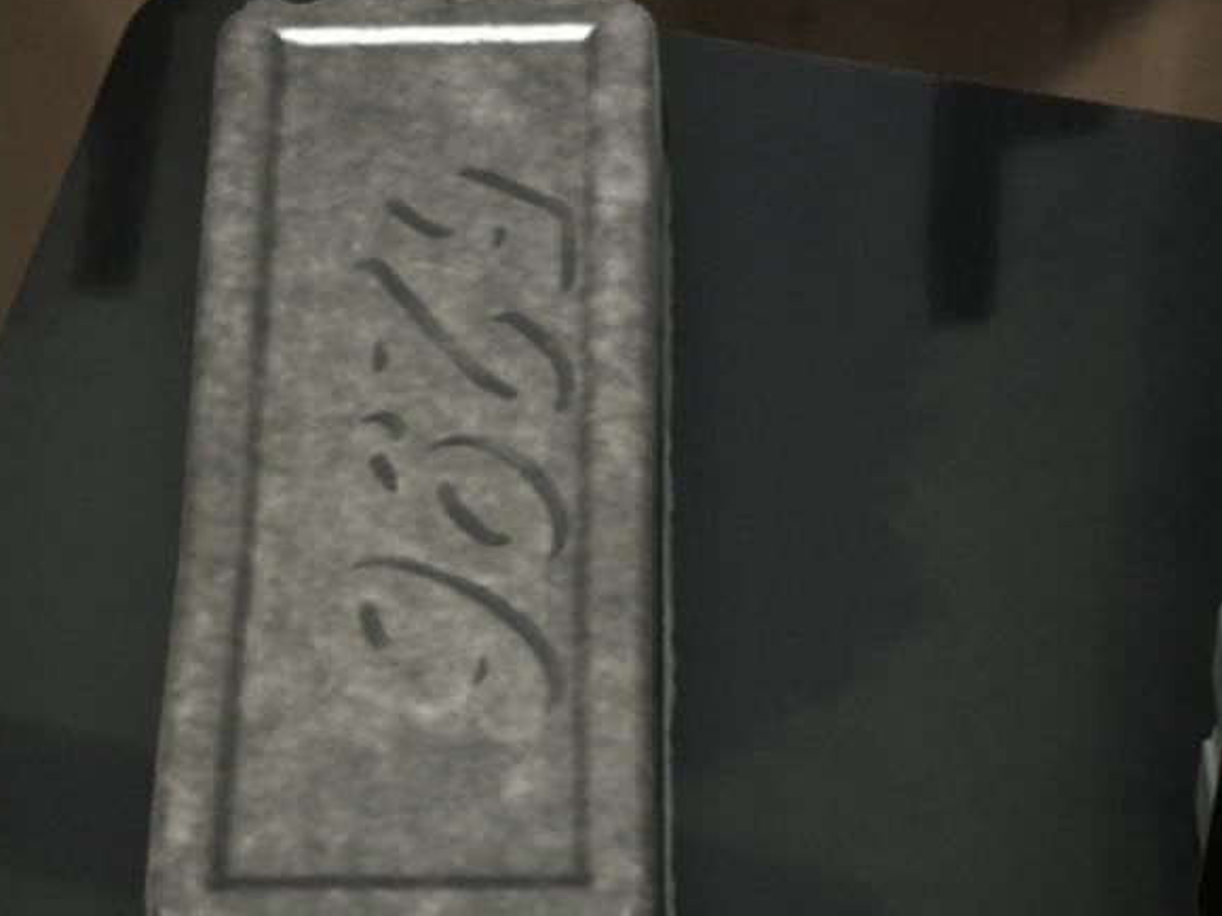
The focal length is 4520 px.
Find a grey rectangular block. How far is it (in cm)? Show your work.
Location: (338, 684)
Endpoints: (187, 452), (672, 452)
Size in the image = 672 - 187 = 485 px
Real size ≈ 5.3 cm
Distance = focal length * real size / size in the image = 4520 * 5.3 / 485 = 49.4 cm
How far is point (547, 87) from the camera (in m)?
0.511
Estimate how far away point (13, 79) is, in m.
1.221
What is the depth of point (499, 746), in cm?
45.7
